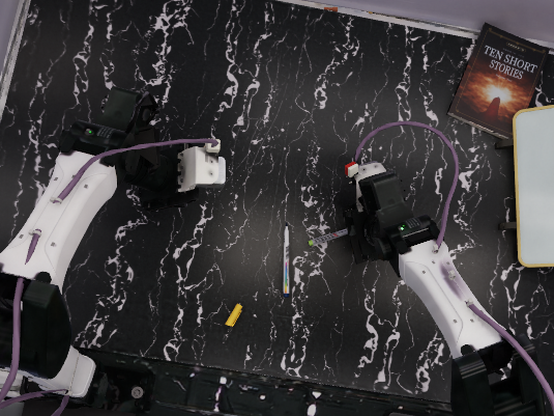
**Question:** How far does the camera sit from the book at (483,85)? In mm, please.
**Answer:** 1121 mm.

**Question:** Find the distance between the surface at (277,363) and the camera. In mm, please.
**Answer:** 1024 mm.

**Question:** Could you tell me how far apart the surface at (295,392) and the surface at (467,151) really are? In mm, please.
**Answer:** 559 mm.

